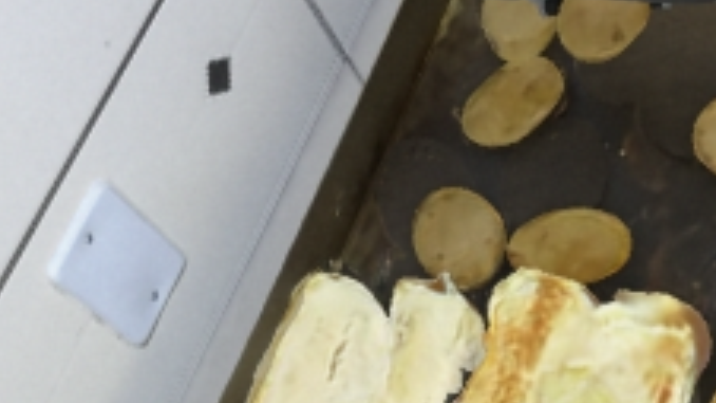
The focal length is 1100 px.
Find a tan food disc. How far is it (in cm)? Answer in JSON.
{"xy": [476, 236], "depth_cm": 82.7}
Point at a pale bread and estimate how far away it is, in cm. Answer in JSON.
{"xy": [369, 398], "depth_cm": 78.0}
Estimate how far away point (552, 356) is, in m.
0.738
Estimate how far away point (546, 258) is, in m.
0.792
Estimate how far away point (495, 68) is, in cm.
91.5
